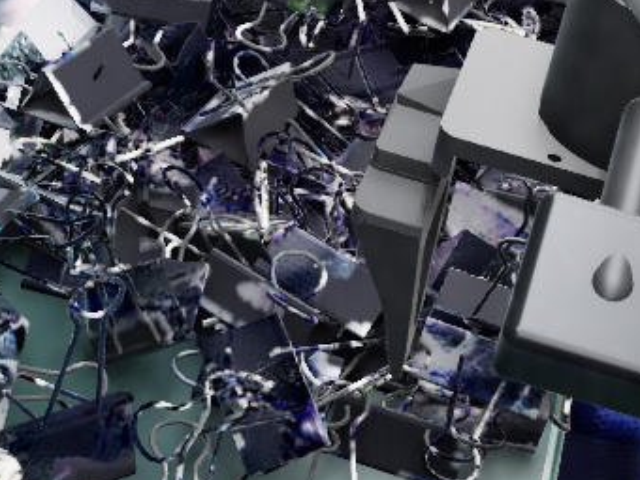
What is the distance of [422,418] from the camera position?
71.0cm

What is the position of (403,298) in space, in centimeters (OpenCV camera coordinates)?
(2.3, 1.6, 53.1)

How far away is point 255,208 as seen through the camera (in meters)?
0.755

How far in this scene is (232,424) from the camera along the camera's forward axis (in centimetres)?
67.3

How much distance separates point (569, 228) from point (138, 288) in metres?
0.296

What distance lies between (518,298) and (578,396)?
0.028m

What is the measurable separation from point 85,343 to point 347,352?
0.338 ft

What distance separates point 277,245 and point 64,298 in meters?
0.091

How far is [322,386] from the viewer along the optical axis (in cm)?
70.8

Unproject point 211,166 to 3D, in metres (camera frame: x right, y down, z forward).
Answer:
(-0.043, -0.029, 0.761)

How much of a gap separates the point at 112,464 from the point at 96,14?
0.863 feet

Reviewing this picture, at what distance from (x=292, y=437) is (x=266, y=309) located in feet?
0.205

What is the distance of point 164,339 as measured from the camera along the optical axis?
0.700 m

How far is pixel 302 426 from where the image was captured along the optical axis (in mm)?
680

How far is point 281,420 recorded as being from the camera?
67.9 cm

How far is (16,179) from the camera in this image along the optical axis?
0.771 m

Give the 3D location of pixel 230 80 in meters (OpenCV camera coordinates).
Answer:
(-0.039, -0.070, 0.830)

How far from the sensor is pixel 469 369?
722 millimetres
